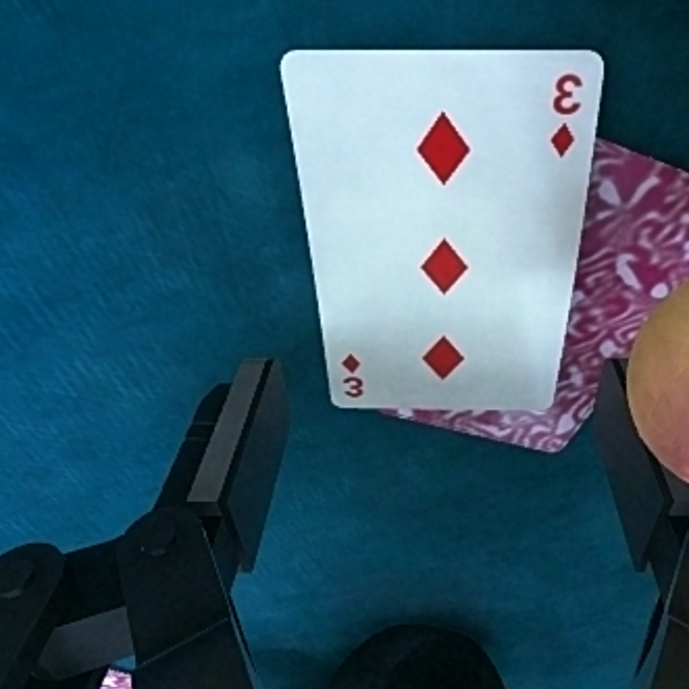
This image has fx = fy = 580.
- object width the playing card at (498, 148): 6 centimetres.
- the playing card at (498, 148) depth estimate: 11 centimetres.
